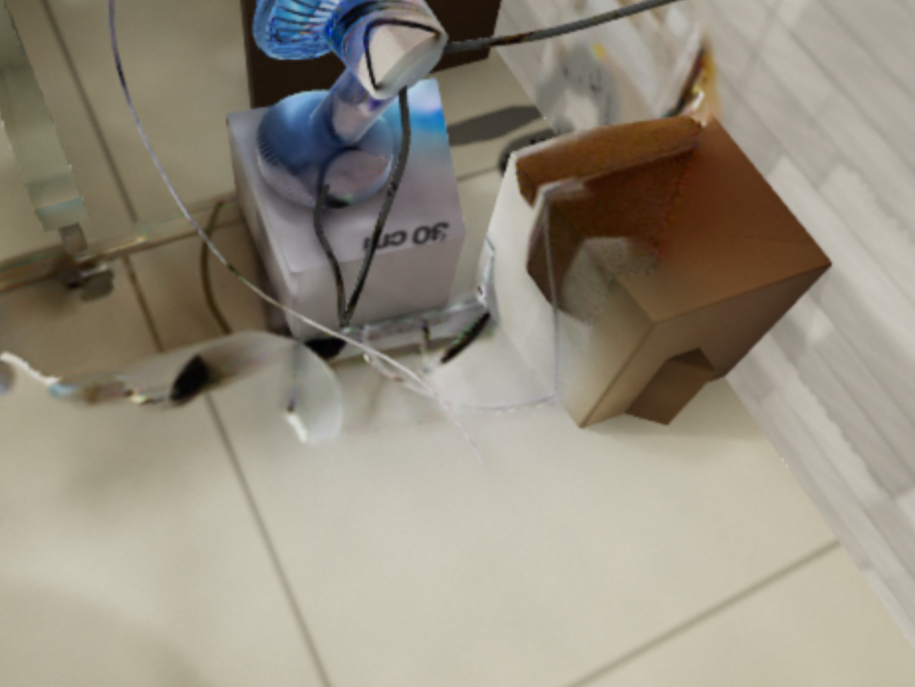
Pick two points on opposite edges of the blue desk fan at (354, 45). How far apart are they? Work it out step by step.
Real size ≈ 16.3 cm
Endpoints: (262, 49), (444, 43)
Size in the image = √((444 - 262)² + (49 - 43)²) = 182 px
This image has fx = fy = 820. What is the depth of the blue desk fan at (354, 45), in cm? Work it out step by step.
Depth = focal length · real size / size in the image = 820 · 16.3 / 182 = 73.4 cm
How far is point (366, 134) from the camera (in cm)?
85.3
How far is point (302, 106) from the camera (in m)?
0.852
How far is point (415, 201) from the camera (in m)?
0.878
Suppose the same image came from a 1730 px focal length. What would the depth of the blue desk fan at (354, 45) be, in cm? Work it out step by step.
Depth = focal length · real size / size in the image = 1730 · 16.3 / 182 = 154.9 cm
